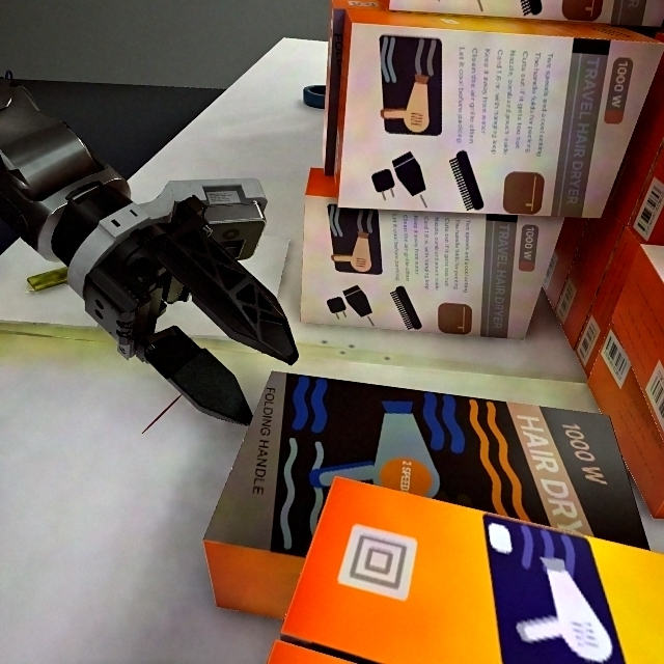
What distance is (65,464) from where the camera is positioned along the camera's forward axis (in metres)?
0.336

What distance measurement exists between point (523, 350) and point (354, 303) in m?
0.142

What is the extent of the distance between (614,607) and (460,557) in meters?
0.043

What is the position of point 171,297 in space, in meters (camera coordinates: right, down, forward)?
(-0.088, -0.019, 0.311)

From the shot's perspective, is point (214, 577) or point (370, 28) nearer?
point (214, 577)

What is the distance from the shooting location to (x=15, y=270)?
0.498 metres

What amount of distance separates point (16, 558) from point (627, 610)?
278mm

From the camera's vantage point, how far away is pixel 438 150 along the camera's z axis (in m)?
0.362

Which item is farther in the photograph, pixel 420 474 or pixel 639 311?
pixel 639 311

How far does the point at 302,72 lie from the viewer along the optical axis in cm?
118.1

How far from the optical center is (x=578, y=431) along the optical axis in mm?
290

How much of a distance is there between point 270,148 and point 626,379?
23.50 inches

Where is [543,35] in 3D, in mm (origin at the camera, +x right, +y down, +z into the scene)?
(121, -170, 325)

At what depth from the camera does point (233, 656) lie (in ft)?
0.826

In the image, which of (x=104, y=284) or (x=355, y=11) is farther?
(x=355, y=11)

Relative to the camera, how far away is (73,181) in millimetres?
296

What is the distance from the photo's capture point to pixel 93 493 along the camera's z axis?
32.0 cm
